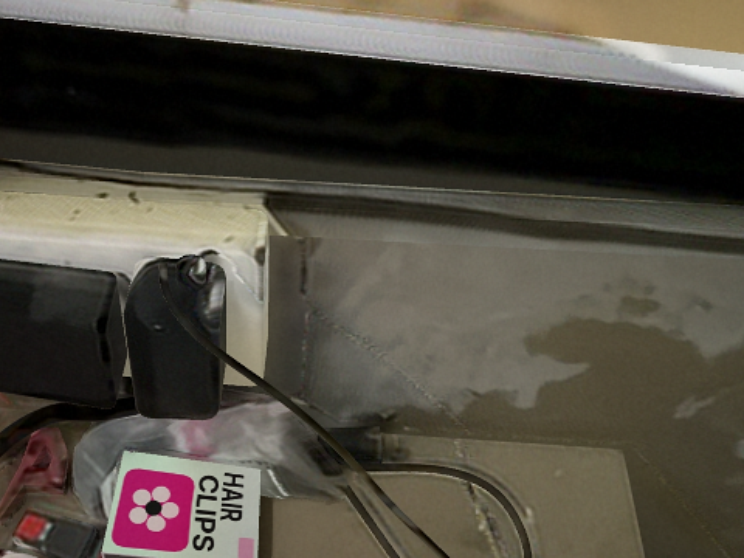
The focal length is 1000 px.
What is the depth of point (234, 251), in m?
0.430
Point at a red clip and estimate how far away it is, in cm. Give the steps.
Pixel: (51, 440)
Edges: (17, 470), (63, 492)
Size in the image = sqrt((63 - 17)^2 + (492 - 470)^2) = 51 px
Actual size ≈ 2.6 cm
Depth = focal length * actual size / size in the image = 1000 * 2.6 / 51 = 51.0 cm
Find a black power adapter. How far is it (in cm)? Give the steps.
Pixel: (68, 341)
Edges: (12, 393), (27, 262)
Size in the image = sqrt((27 - 12)^2 + (393 - 262)^2) = 132 px
Actual size ≈ 6.0 cm
Depth = focal length * actual size / size in the image = 1000 * 6.0 / 132 = 45.5 cm
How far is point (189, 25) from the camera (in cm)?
31.4
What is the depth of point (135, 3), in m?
0.311
